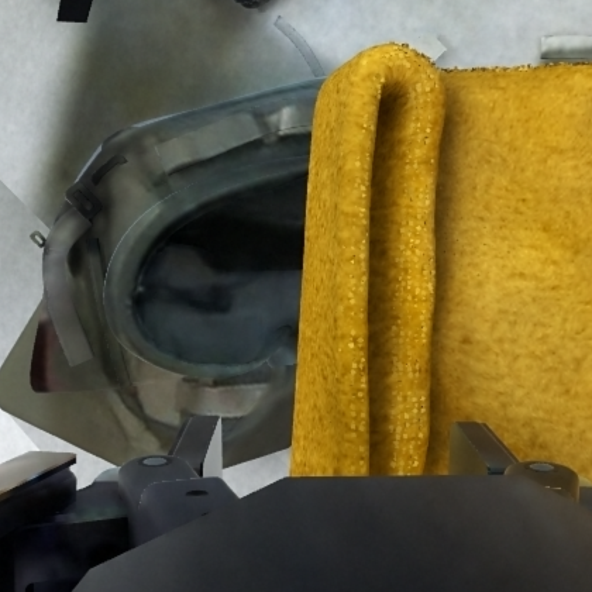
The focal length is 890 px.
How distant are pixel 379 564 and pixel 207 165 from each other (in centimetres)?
61.3

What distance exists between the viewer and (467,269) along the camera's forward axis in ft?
0.747

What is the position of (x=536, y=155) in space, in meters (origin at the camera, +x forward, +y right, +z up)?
(0.223, 0.061, 0.036)

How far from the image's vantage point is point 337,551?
0.159 ft

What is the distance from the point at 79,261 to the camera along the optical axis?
2.096 ft

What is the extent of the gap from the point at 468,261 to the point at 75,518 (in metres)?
0.127

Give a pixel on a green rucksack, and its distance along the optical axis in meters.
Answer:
(209,188), 0.617 meters

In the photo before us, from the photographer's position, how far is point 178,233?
619 millimetres

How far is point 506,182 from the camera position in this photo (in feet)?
0.741

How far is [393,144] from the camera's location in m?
0.228

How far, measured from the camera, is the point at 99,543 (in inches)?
5.47

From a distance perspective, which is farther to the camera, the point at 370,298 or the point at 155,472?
the point at 370,298

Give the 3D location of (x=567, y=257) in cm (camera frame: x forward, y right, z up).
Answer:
(21.9, 6.7, 1.0)

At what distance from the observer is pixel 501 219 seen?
22.7 centimetres

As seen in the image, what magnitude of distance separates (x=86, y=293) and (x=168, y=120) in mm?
153

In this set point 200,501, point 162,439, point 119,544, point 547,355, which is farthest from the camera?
point 162,439

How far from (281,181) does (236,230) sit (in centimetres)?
5.3

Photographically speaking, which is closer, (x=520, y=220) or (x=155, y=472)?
(x=155, y=472)
